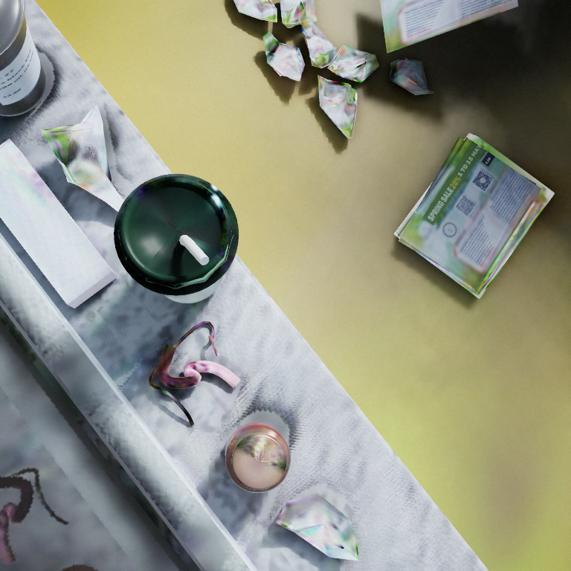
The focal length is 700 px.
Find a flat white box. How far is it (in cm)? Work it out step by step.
Pixel: (46, 242)
Edges: (19, 241), (63, 207)
Span in the image = √((63 − 19)² + (241 − 207)²) = 56 px
True span ≈ 4.3 cm
Distance from the camera = focal length × true span ÷ span in the image = 700 × 4.3 ÷ 56 = 53.8 cm
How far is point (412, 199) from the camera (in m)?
0.784
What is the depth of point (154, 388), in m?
0.562
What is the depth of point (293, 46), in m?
0.789
